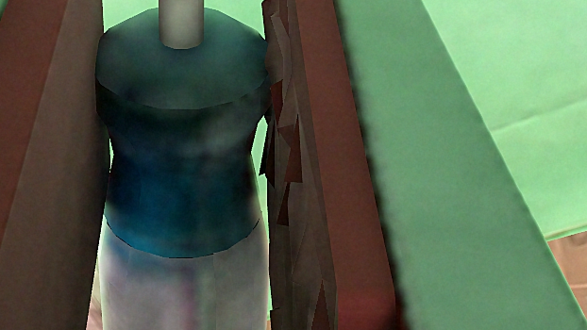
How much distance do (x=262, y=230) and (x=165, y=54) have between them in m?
0.017

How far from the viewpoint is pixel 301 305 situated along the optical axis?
4.9 centimetres

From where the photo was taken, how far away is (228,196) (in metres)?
0.077

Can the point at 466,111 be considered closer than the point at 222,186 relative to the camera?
Yes

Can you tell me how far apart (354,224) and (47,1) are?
2.4 centimetres

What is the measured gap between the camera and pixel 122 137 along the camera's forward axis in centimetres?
7.3

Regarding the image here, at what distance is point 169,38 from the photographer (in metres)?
0.072

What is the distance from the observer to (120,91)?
71 mm

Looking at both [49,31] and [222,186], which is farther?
[222,186]

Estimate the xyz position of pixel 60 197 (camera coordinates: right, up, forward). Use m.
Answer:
(-0.012, -0.002, 0.057)

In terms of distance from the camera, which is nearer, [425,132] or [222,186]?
[425,132]

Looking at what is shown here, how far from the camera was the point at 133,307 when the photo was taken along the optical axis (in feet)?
0.267

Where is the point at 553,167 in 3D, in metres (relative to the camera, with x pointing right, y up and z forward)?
(0.052, 0.000, 0.230)

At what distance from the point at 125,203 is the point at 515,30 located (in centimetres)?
14.5

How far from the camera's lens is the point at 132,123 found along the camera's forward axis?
2.80 inches

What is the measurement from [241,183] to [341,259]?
3.8 cm

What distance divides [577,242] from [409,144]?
0.209 meters

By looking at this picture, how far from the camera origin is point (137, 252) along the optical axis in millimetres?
79

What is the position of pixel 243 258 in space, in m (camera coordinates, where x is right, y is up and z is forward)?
(-0.004, -0.007, 0.081)

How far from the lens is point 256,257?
0.269ft
